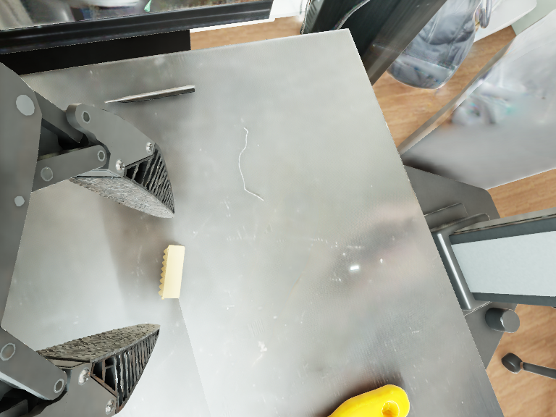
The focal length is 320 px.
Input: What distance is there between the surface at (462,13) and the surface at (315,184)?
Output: Best guess: 1.112 metres.
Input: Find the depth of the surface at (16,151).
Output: It's roughly 0.071 metres from the lens.
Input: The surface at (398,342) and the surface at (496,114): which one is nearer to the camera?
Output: The surface at (398,342).
